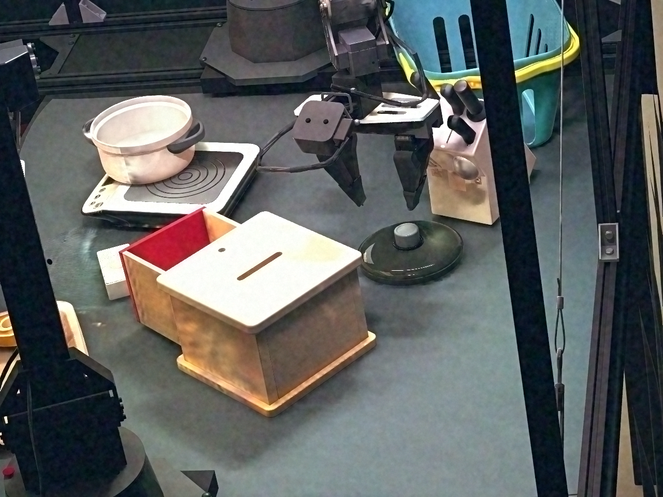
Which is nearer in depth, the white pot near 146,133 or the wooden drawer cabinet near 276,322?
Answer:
wooden drawer cabinet
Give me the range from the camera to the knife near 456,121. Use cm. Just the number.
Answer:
204
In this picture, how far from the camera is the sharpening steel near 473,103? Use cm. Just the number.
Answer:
207
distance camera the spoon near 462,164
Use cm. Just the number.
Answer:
207
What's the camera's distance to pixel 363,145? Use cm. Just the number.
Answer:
234
